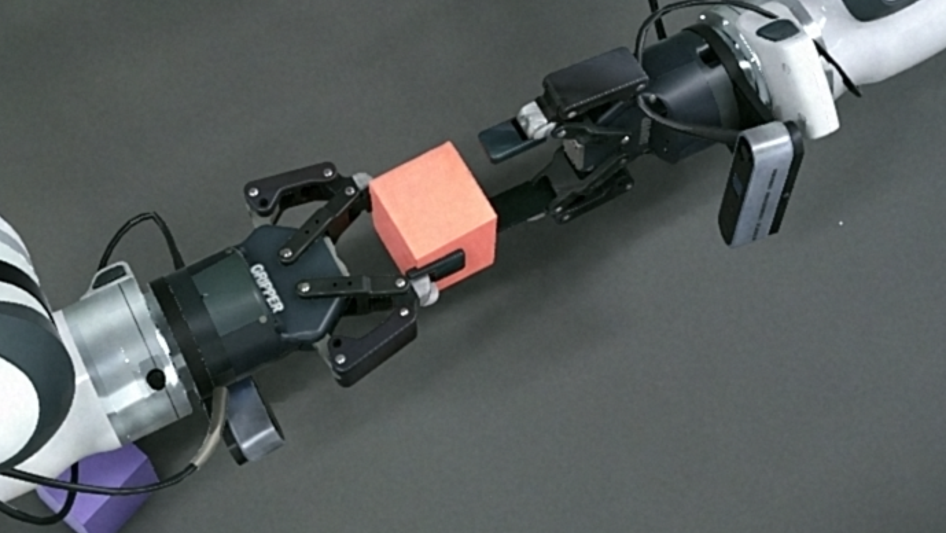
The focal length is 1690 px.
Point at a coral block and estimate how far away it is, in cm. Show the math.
Location: (451, 203)
Edge pixels: (405, 163), (464, 277)
Span in pixels = √((464 − 405)² + (277 − 163)²) = 128 px
True span ≈ 8.3 cm
Depth = focal length × true span ÷ span in pixels = 1690 × 8.3 ÷ 128 = 109.6 cm
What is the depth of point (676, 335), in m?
1.249
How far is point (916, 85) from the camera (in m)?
1.350
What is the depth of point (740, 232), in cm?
105.1
